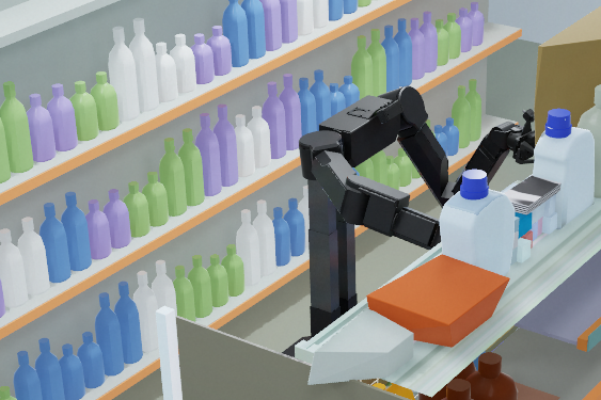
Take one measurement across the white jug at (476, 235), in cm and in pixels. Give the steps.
True span: about 16.2 cm
Opposite edges: (467, 262), (493, 190)
Span in the image = sqrt((493 - 467)^2 + (262 - 190)^2) = 77 px
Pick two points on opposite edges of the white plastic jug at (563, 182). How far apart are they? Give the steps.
True span: about 20.9 cm
Opposite edges: (563, 137), (563, 226)
Span in the image = 226 - 137 = 89 px
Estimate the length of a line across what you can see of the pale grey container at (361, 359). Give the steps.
True span: about 12.3 cm
Opposite edges: (337, 331), (377, 378)
Span in the image = sqrt((377 - 337)^2 + (378 - 331)^2) = 62 px
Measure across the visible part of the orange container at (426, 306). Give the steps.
True span: about 22.6 cm
Opposite edges: (388, 282), (489, 318)
Span in the image = sqrt((489 - 388)^2 + (318 - 282)^2) = 107 px
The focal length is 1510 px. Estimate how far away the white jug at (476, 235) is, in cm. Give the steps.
Depth = focal length * true span / span in the image = 1510 * 16.2 / 77 = 317.7 cm
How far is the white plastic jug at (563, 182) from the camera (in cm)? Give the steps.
Depth = focal length * true span / span in the image = 1510 * 20.9 / 89 = 354.6 cm
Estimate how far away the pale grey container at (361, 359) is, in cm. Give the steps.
Depth = focal length * true span / span in the image = 1510 * 12.3 / 62 = 299.6 cm
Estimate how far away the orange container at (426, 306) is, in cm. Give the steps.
Depth = focal length * true span / span in the image = 1510 * 22.6 / 107 = 318.9 cm
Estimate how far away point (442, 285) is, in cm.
308.0
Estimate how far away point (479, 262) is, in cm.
317.7
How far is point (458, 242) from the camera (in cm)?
316.0
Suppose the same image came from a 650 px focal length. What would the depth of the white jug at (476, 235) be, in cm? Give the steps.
Depth = focal length * true span / span in the image = 650 * 16.2 / 77 = 136.8 cm
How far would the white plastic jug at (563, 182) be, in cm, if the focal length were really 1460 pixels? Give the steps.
Depth = focal length * true span / span in the image = 1460 * 20.9 / 89 = 342.9 cm
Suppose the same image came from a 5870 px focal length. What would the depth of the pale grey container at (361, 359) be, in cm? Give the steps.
Depth = focal length * true span / span in the image = 5870 * 12.3 / 62 = 1164.5 cm
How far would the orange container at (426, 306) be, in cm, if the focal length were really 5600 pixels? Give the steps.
Depth = focal length * true span / span in the image = 5600 * 22.6 / 107 = 1182.8 cm
